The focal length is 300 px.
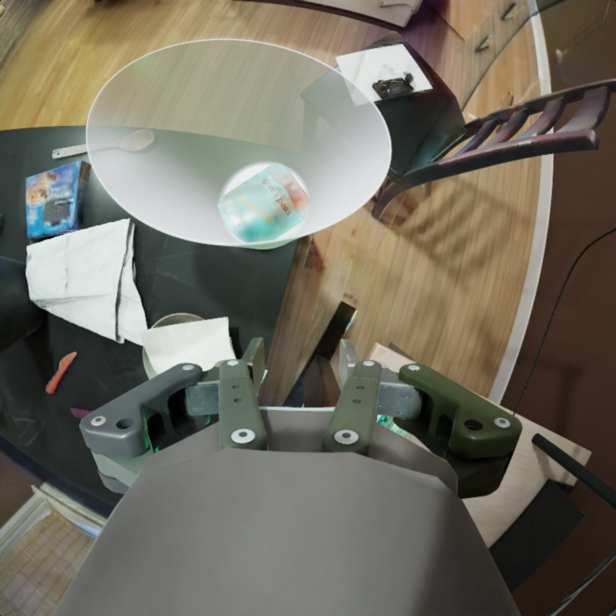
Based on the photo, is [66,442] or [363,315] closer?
[66,442]

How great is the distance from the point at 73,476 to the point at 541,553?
1.365 meters

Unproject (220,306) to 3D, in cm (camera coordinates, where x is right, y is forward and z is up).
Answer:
(-15.9, 52.7, 0.2)

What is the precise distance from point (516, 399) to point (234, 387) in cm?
157.6

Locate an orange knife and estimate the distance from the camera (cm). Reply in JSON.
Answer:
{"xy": [66, 363], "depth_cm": 52.2}

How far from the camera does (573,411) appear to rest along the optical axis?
822 mm

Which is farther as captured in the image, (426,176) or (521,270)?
(521,270)

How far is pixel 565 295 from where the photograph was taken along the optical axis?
1017 mm

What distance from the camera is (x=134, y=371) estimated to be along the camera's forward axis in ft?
1.760

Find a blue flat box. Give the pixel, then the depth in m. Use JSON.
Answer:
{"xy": [50, 188], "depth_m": 0.441}

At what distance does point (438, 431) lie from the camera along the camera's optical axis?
9.7 centimetres

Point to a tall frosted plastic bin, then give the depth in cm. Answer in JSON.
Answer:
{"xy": [193, 157], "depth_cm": 35.8}

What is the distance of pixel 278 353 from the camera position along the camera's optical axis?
1.317 m

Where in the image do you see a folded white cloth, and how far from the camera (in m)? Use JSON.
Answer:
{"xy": [92, 281], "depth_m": 0.474}

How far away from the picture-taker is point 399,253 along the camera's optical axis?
4.203ft

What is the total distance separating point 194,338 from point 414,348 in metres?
1.113

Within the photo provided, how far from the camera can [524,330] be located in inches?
49.09

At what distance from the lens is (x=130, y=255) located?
0.491 m

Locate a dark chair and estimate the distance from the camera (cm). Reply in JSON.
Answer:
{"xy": [421, 150], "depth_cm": 79.3}

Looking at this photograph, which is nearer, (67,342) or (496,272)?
(67,342)

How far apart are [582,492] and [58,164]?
6.206ft

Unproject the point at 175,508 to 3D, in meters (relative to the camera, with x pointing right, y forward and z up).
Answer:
(-0.015, 0.027, -0.023)
